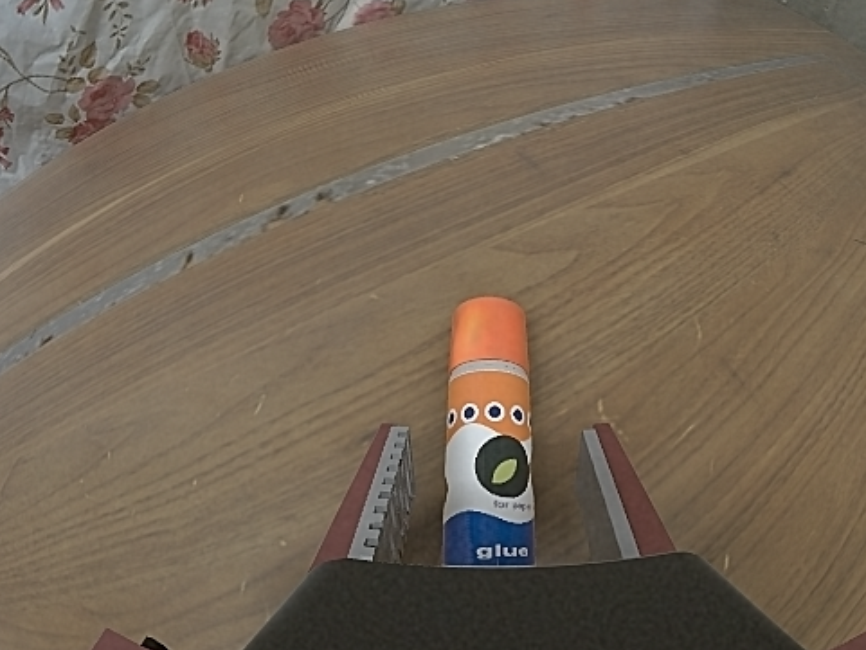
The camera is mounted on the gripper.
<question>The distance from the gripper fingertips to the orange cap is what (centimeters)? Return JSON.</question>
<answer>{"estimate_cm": 5.6}</answer>
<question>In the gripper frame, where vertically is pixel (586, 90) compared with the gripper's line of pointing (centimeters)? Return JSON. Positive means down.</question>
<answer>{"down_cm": -12.2}</answer>
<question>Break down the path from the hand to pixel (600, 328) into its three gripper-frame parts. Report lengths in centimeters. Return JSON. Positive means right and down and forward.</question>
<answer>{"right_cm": 4.4, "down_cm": -0.1, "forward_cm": 8.1}</answer>
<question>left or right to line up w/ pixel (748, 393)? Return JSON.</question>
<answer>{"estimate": "right"}</answer>
